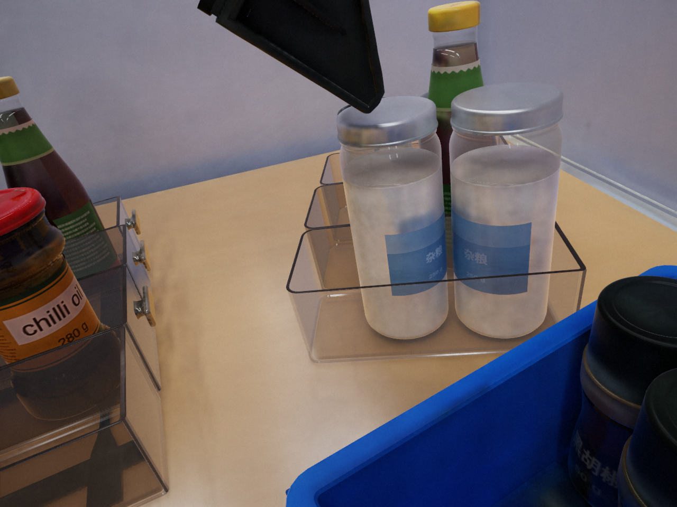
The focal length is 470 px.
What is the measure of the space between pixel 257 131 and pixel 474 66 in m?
0.441

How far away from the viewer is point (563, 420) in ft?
0.680

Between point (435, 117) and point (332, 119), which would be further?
point (332, 119)

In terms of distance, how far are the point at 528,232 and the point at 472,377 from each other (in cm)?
11.3

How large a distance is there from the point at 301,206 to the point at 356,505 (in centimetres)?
39.9

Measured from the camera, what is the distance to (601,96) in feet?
1.564

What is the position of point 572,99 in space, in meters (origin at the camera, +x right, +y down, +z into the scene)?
(0.261, -0.173, 0.521)

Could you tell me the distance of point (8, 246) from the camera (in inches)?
9.73

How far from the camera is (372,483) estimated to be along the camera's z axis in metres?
0.157

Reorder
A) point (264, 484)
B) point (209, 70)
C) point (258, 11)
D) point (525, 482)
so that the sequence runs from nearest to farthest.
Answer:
point (258, 11) → point (525, 482) → point (264, 484) → point (209, 70)

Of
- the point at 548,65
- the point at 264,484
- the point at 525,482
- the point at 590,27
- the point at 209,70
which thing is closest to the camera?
the point at 525,482

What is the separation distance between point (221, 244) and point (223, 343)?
158 mm

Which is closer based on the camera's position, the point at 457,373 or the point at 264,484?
the point at 264,484

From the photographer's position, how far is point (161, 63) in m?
0.623

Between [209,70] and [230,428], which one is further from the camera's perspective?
[209,70]

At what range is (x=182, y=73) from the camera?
0.633 metres

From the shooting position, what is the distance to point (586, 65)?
48.7 cm

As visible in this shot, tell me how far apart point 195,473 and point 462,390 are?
0.166 m

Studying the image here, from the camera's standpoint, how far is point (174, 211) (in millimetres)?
574

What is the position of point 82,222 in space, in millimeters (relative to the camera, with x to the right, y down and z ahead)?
(-226, -27, 412)

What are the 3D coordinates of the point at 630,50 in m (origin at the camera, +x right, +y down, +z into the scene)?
(0.268, -0.186, 0.427)

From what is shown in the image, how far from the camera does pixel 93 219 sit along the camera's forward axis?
1.391ft

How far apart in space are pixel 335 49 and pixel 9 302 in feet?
0.726
